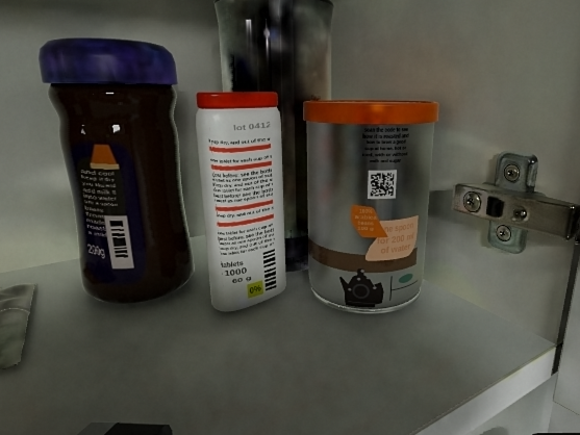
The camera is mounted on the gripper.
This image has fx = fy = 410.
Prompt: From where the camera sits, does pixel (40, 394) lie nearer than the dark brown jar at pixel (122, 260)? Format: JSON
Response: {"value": true}

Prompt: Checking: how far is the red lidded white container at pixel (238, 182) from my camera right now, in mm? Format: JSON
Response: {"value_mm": 220}

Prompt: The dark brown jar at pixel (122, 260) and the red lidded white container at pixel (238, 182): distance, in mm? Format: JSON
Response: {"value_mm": 83}

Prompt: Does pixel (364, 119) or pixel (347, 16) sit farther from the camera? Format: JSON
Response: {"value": "pixel (347, 16)"}

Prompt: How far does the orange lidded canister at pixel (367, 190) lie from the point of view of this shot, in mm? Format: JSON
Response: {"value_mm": 208}

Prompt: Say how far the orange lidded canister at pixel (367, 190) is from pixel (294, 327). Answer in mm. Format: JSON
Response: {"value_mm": 82}

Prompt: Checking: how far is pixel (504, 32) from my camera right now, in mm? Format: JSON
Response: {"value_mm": 192}

